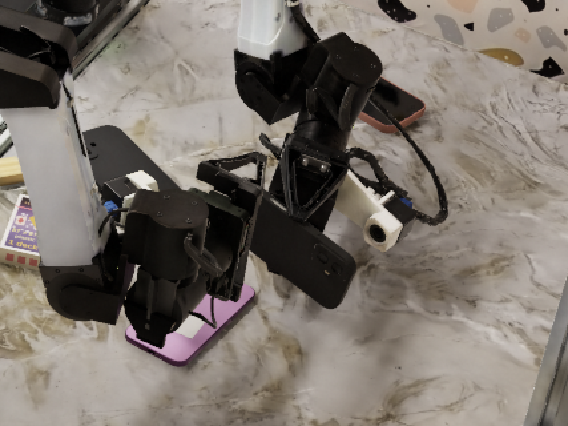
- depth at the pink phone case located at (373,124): 2.89 meters
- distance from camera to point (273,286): 2.65 meters
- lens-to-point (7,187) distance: 2.72 meters
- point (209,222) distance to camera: 2.33 meters
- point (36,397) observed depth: 2.47 meters
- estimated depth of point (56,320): 2.56 meters
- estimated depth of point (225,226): 2.42 meters
